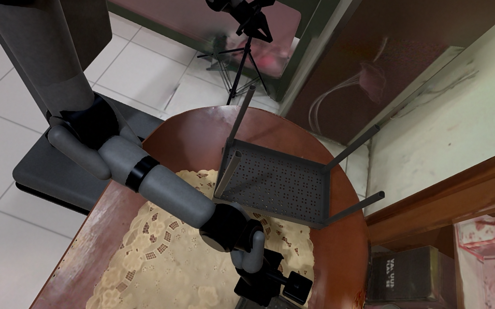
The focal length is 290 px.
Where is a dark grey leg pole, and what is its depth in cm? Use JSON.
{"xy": [334, 161], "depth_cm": 72.7}
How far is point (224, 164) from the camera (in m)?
0.73
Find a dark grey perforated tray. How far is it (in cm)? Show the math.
Location: (311, 166)
Endpoints: (218, 169), (329, 197)
Size in pixels = √((329 - 218)² + (197 - 169)²) = 114 px
Physical size ≈ 28.9 cm
Distance = focal length × physical size / size in pixels = 290 × 28.9 / 114 = 73.5 cm
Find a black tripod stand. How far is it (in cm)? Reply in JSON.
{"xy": [232, 93], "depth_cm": 147.1}
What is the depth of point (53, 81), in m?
0.40
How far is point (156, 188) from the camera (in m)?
0.47
